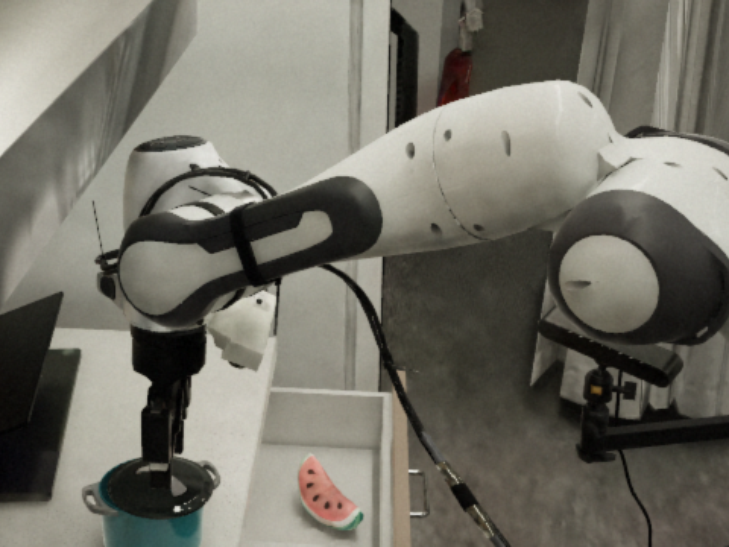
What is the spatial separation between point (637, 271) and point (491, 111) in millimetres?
172

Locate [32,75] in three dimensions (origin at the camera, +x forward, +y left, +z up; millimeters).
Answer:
(642, 181, 108)

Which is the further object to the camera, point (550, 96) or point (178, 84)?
point (178, 84)

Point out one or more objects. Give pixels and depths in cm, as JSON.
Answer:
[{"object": "light grey panel", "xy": [363, 18], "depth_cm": 166.0}, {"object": "watermelon slice toy", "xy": [321, 500], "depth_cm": 160.9}]

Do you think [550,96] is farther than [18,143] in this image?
Yes

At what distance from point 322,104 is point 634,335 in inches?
39.42

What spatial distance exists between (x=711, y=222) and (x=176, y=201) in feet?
1.605

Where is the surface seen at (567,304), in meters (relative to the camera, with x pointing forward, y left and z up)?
(0.798, -0.135, -0.021)

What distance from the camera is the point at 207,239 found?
3.094ft

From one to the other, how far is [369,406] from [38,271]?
552mm

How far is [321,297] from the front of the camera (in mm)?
1832

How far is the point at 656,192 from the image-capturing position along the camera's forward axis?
2.583 feet

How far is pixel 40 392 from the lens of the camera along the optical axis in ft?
5.150

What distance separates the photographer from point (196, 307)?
97.2 centimetres

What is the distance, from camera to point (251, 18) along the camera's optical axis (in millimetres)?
1661

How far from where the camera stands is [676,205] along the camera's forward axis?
0.780 metres

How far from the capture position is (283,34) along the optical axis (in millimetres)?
1669

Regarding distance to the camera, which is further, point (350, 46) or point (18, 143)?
point (350, 46)
